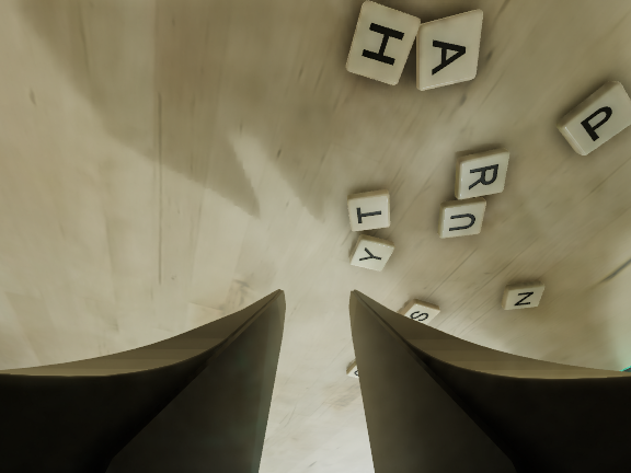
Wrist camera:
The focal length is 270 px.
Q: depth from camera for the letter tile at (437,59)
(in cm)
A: 8.8 cm
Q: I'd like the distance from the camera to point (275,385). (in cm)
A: 24.8 cm
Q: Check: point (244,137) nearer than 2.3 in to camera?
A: no
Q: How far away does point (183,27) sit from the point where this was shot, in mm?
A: 90 mm
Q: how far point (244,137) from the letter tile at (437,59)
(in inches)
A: 3.0 in
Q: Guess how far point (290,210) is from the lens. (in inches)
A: 5.2 in
